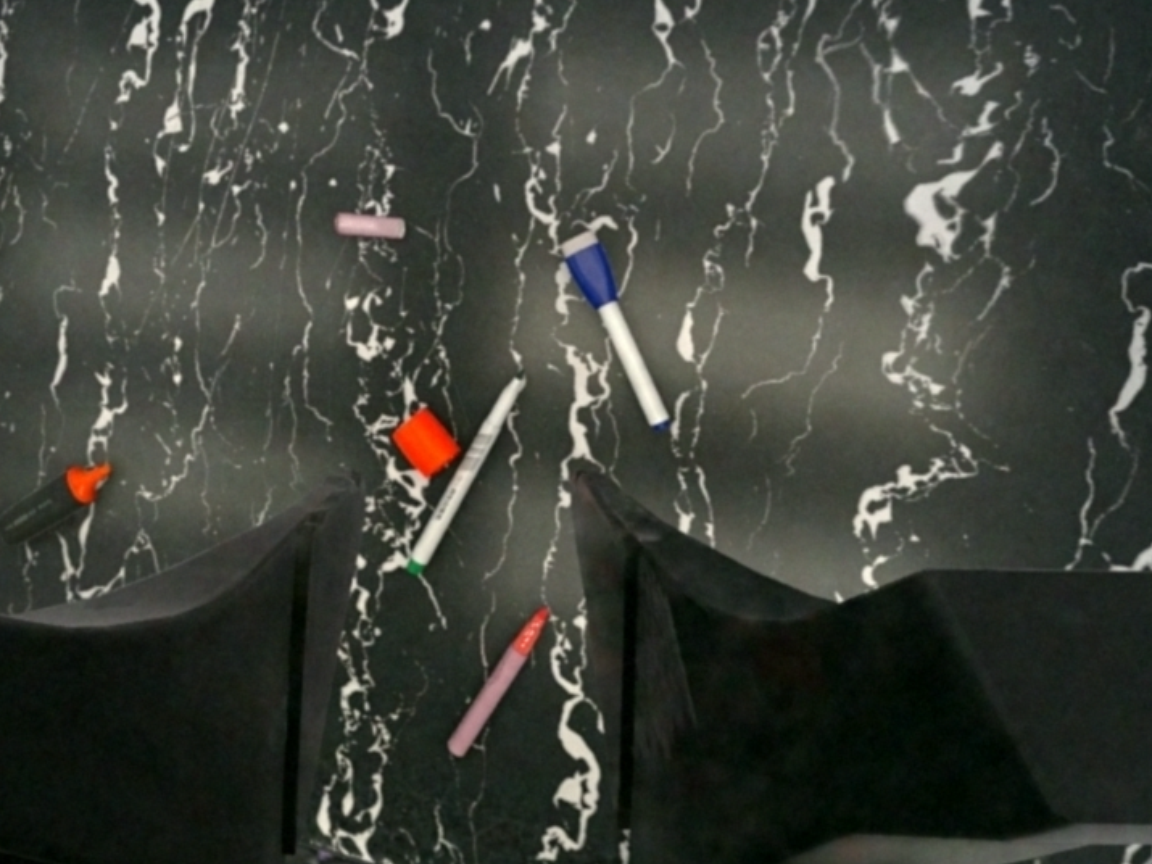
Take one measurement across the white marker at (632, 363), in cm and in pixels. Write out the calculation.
Real size ≈ 7.2 cm
Edge pixels: (606, 304), (662, 428)
Size in pixels = √((662 - 606)² + (428 - 304)²) = 136 px
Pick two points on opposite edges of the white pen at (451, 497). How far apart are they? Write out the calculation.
Real size ≈ 13.4 cm
Edge pixels: (411, 571), (523, 369)
Size in pixels = √((523 - 411)² + (571 - 369)²) = 231 px
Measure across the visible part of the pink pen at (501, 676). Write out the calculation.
Real size ≈ 10.1 cm
Edge pixels: (453, 752), (545, 609)
Size in pixels = √((545 - 453)² + (752 - 609)²) = 170 px
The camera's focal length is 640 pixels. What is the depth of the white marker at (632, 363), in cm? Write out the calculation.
Depth = focal length · real size / size in pixels = 640 · 7.2 / 136 = 33.9 cm
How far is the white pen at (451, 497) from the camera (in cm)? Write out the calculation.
Depth = focal length · real size / size in pixels = 640 · 13.4 / 231 = 37.1 cm
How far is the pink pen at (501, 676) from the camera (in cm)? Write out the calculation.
Depth = focal length · real size / size in pixels = 640 · 10.1 / 170 = 38.0 cm
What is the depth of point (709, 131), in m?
0.34
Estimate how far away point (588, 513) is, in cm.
12.8
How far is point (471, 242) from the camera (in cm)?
36.8
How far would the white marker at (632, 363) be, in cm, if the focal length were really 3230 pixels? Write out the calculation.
Depth = focal length · real size / size in pixels = 3230 · 7.2 / 136 = 171.0 cm
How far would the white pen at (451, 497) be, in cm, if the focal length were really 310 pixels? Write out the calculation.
Depth = focal length · real size / size in pixels = 310 · 13.4 / 231 = 18.0 cm
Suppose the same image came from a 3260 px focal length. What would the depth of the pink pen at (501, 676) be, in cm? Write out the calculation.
Depth = focal length · real size / size in pixels = 3260 · 10.1 / 170 = 193.7 cm
